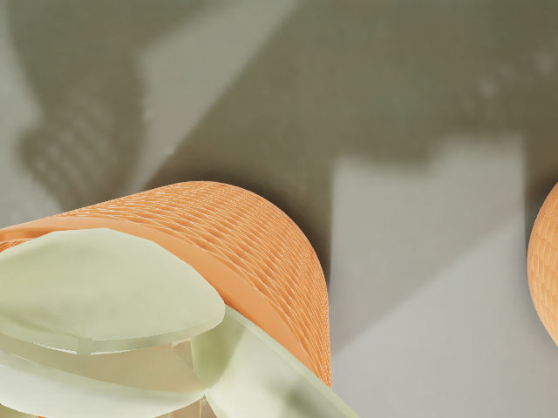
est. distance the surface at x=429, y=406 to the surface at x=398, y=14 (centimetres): 13
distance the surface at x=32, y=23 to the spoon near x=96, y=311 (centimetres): 17
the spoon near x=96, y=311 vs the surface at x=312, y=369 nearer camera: spoon near x=96, y=311
